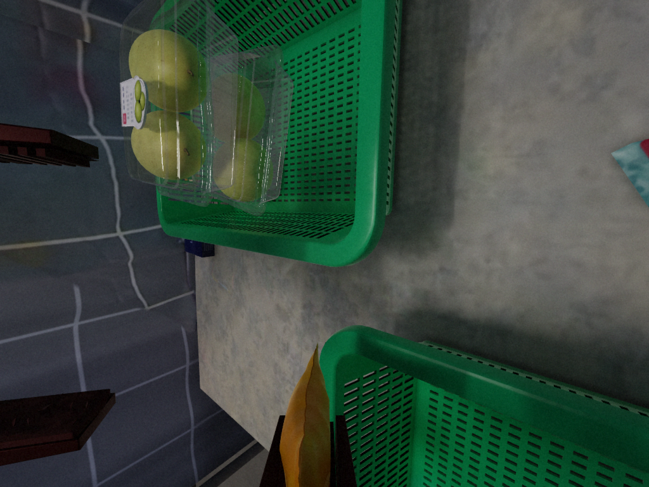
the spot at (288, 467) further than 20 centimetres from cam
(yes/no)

No

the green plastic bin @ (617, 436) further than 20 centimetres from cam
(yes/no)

No

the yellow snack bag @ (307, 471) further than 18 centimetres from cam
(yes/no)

No

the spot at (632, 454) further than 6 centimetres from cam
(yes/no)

Yes

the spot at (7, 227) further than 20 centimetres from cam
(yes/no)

Yes

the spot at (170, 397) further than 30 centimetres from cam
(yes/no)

Yes

